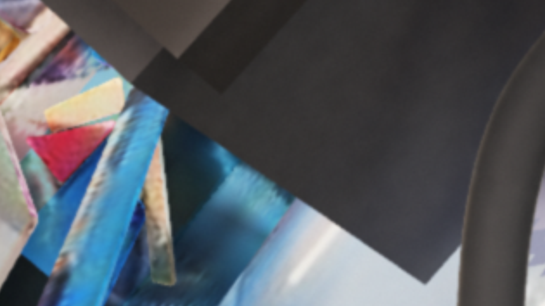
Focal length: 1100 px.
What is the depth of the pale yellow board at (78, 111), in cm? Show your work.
Physical size ≈ 5.0 cm
Edge pixels: (48, 124), (122, 93)
Apparent size = √((122 − 48)² + (124 − 93)²) = 80 px
Distance = focal length × physical size ÷ apparent size = 1100 × 5.0 ÷ 80 = 68.8 cm
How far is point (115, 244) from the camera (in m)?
0.448
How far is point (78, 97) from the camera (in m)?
0.674
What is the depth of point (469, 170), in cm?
44.1
